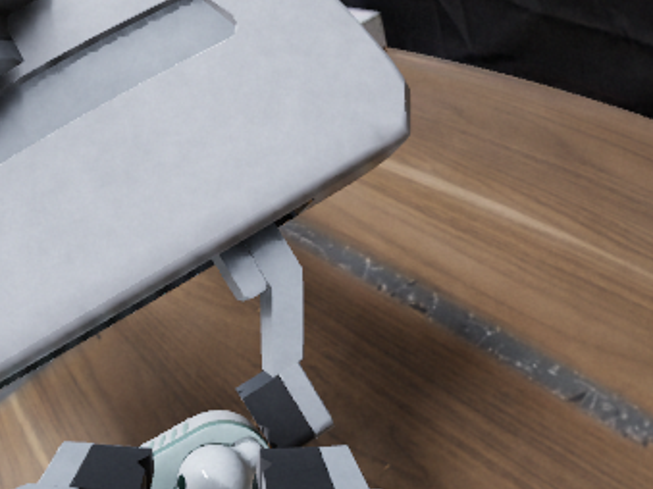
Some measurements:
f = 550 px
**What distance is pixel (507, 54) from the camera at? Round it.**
0.53 m.

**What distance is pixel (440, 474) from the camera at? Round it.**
0.26 m.

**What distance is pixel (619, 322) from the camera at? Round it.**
0.30 m.

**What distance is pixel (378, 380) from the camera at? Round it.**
0.31 m.

